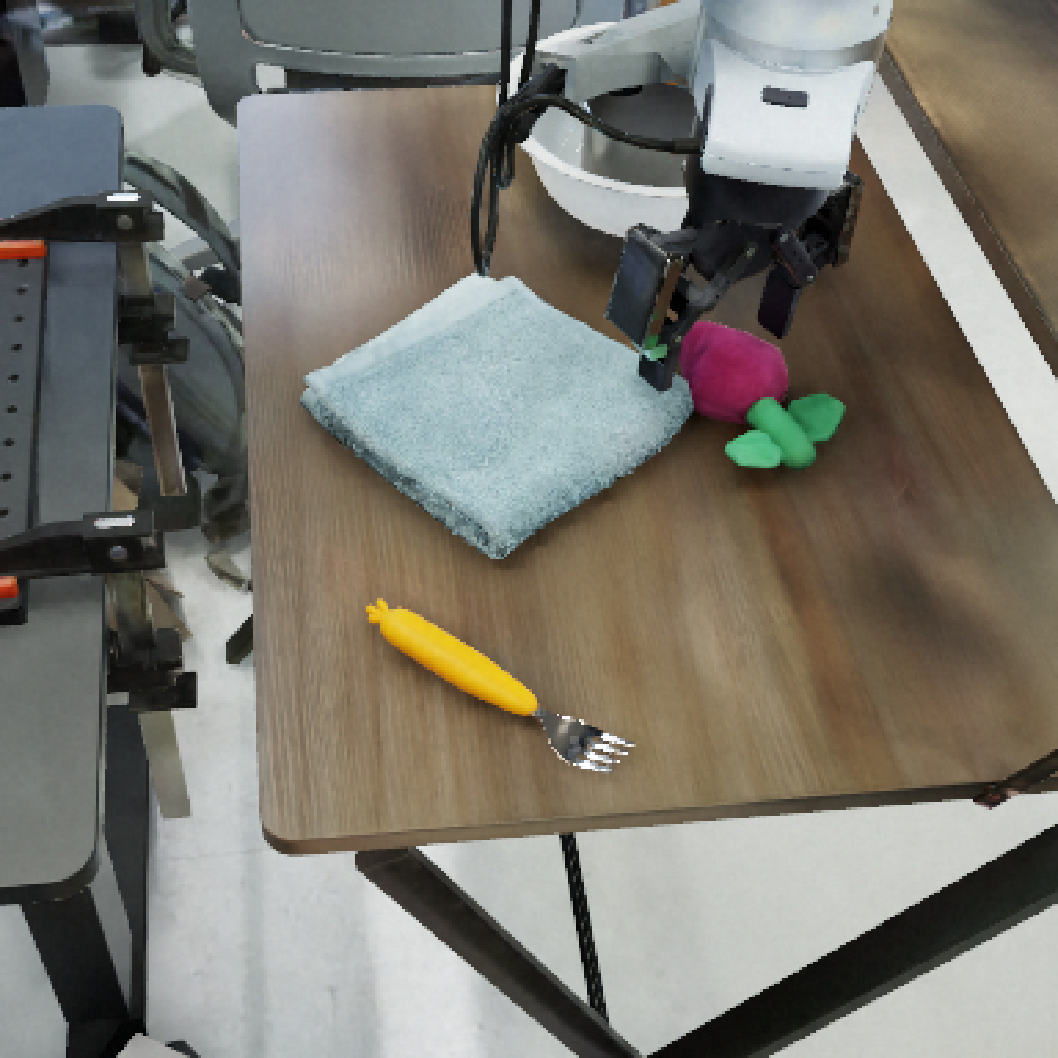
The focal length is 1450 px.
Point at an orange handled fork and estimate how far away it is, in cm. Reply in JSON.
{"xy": [475, 679], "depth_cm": 70.3}
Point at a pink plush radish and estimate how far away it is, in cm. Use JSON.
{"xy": [714, 373], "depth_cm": 82.5}
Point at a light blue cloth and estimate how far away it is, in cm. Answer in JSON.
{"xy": [530, 428], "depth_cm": 80.8}
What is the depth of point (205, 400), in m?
1.613
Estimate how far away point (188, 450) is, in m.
1.633
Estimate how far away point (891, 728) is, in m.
0.706
